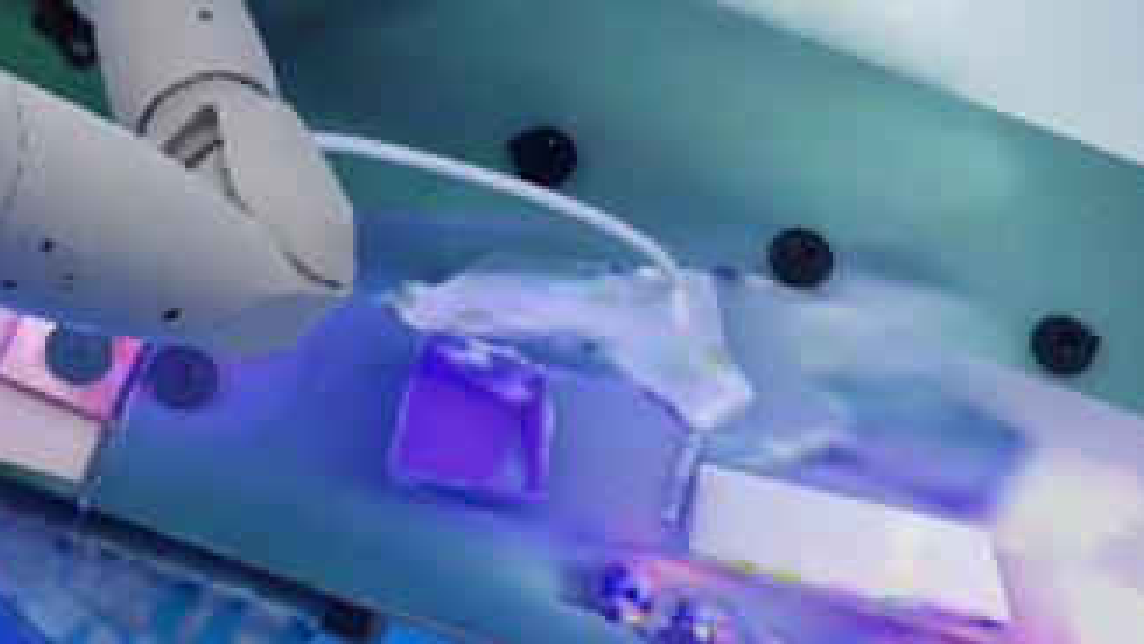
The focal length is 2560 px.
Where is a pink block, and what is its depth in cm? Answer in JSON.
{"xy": [96, 404], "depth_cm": 196.9}
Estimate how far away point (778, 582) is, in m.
2.02
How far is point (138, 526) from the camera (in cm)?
201.9
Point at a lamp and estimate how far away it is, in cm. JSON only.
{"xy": [610, 225], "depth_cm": 191.3}
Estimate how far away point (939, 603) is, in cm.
201.1
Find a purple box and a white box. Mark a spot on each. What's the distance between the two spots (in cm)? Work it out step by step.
Purple box: at (449, 418), depth: about 202.6 cm
White box: at (729, 519), depth: about 200.9 cm
Gap in the image plane: about 23.4 cm
Depth gap = 202.6 - 200.9 = 1.7 cm
Total distance = sqrt(gap in the image plane^2 + depth gap^2) = sqrt(23.4^2 + 1.7^2) = 23.5 cm
